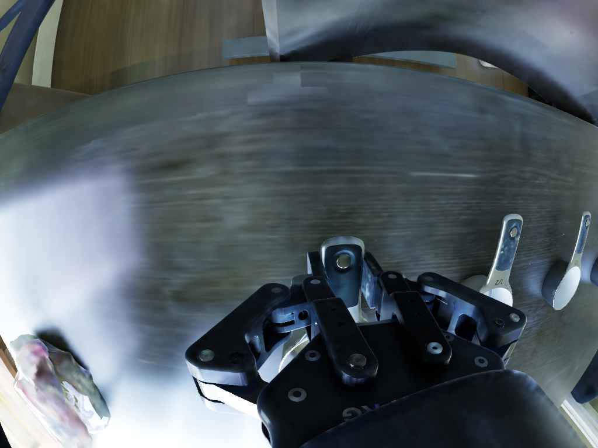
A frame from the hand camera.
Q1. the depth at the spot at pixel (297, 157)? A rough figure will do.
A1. ~8 in.

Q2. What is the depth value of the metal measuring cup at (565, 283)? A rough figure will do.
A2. ~9 in.

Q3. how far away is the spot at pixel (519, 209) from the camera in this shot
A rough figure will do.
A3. ~8 in.

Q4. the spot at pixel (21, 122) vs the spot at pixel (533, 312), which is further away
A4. The spot at pixel (21, 122).

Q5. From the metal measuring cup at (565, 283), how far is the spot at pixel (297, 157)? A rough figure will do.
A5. ~16 in.

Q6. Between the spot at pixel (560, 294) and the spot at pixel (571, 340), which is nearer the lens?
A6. The spot at pixel (560, 294).

